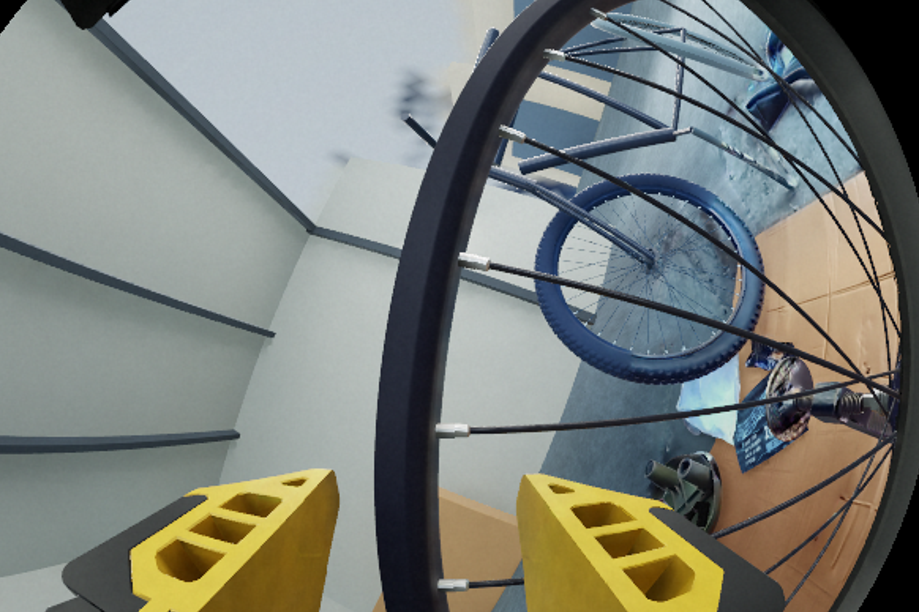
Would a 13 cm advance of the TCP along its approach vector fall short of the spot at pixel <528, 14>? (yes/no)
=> no
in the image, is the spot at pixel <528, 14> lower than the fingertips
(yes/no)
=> no
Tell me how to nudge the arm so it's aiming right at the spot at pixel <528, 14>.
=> 3.6 cm to the right, 14.9 cm up
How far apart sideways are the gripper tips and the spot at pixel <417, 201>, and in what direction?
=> 0.3 cm to the left
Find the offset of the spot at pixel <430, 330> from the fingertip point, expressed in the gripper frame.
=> 0.0 cm to the right, 4.0 cm up, 1.4 cm forward
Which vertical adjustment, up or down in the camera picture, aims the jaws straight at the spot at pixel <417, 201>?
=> up
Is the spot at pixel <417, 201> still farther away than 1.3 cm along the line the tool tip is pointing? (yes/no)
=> yes
